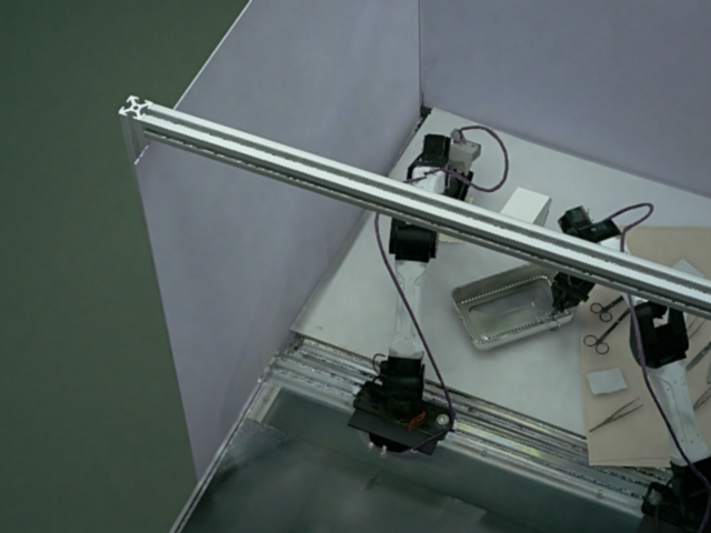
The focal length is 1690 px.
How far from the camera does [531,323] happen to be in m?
3.54

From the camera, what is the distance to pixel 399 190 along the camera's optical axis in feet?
8.16

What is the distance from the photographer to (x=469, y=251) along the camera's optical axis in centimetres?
367.5

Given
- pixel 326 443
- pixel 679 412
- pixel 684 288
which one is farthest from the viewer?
pixel 326 443

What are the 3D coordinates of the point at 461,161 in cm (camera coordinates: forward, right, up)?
(362.5, 22.8, 22.5)

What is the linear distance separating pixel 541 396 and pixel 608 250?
1.08m

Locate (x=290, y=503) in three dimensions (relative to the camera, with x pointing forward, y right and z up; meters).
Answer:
(3.300, -0.127, -0.463)

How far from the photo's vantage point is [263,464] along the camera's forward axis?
3357 mm

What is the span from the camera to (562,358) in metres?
3.49

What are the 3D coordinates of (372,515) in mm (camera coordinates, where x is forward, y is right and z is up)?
(3276, 33, -483)

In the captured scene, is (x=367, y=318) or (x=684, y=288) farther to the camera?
(x=367, y=318)

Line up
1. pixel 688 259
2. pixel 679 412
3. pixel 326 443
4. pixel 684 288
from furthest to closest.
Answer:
pixel 688 259 → pixel 326 443 → pixel 679 412 → pixel 684 288

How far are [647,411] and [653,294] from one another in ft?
3.51

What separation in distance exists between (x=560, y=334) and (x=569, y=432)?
237 millimetres

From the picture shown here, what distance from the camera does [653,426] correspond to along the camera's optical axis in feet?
11.08

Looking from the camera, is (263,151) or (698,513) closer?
(263,151)

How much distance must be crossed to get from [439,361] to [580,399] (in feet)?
0.99

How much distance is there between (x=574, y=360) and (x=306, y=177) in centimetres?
115.7

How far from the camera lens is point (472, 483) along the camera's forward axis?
3.31 m

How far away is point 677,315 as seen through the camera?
3.09 metres

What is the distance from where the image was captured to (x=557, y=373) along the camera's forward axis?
11.379 ft

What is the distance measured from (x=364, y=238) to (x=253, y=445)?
57.6 cm

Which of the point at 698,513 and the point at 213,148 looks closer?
the point at 213,148
